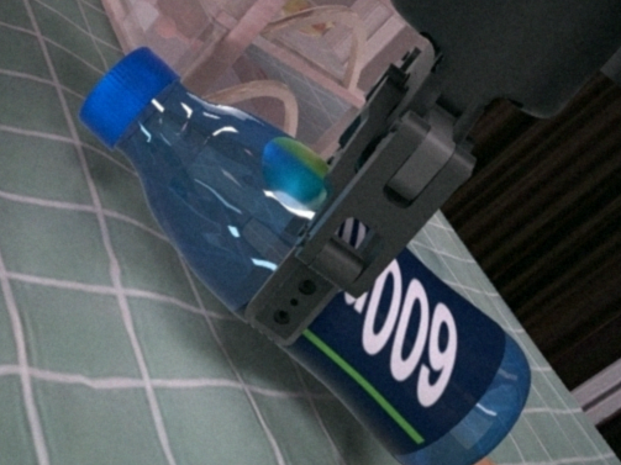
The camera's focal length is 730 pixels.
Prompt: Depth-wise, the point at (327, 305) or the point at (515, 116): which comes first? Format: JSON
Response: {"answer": "point at (327, 305)"}

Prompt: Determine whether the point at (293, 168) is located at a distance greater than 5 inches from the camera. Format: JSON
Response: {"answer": true}

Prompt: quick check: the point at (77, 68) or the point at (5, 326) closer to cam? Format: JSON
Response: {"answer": "point at (5, 326)"}

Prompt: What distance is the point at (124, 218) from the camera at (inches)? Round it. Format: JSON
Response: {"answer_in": 12}

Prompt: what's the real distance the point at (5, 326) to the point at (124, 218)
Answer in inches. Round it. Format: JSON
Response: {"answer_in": 4}

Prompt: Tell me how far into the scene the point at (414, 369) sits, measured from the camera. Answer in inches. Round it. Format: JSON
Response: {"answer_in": 11}

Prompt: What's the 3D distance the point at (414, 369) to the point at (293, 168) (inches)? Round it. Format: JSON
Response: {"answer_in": 3}

